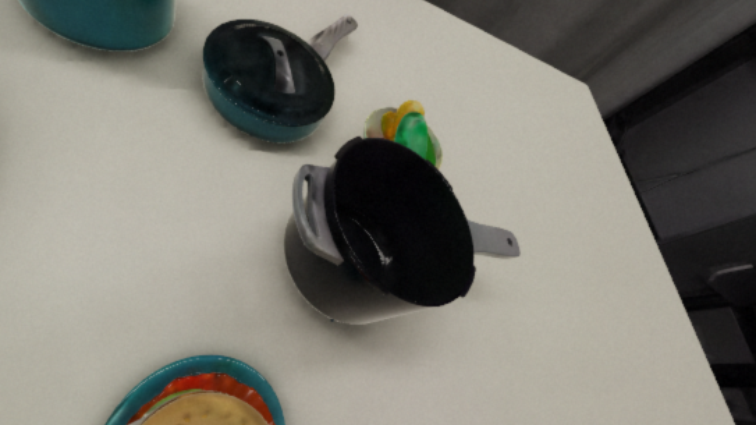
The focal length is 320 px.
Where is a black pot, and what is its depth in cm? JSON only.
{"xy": [371, 265], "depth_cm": 27.3}
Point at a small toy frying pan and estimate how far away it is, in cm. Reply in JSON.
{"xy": [265, 130], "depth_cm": 26.1}
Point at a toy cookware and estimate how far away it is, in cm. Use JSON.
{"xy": [273, 84], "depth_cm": 25.8}
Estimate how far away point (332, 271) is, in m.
0.180
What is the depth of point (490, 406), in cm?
27.5
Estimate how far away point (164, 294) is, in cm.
20.6
